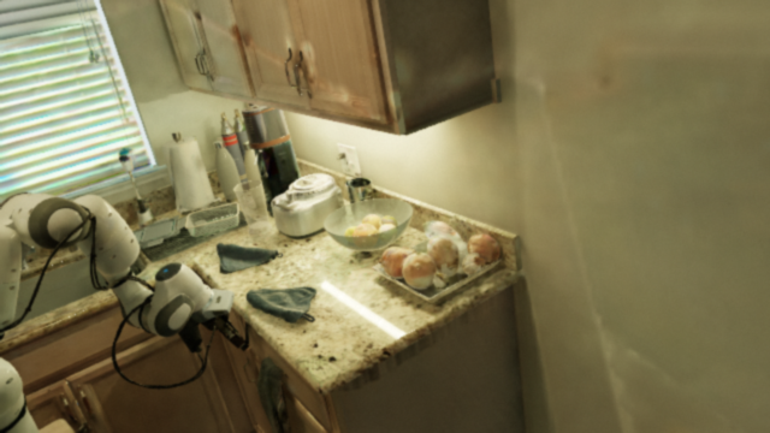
<question>Of the white paper towel roll at [194, 191] and the onion at [445, 256], which lies nearer to the camera?
(1) the white paper towel roll
(2) the onion</question>
<answer>2</answer>
<question>From the camera, how far is the white kitchen appliance at [304, 212]?
(1) 89 cm
(2) 193 cm
(3) 41 cm</question>
<answer>2</answer>
<question>What's farther from the viewpoint: the cabinet door at [235, 65] or the dark blue-grey cloth at [282, 307]?
(1) the dark blue-grey cloth
(2) the cabinet door</question>
<answer>2</answer>
<question>How wide should I open the fingers to get around the white paper towel roll at [194, 191]?
(1) 15 cm
(2) 32 cm
(3) 7 cm</question>
<answer>1</answer>
<question>Estimate how far the onion at [445, 256] lies from the white kitchen appliance at [304, 212] in the physical scene.
(1) 61 cm
(2) 119 cm
(3) 31 cm</question>
<answer>1</answer>
<question>How long is the white paper towel roll at [194, 191] at its longest point?
(1) 29 cm
(2) 16 cm
(3) 51 cm</question>
<answer>1</answer>
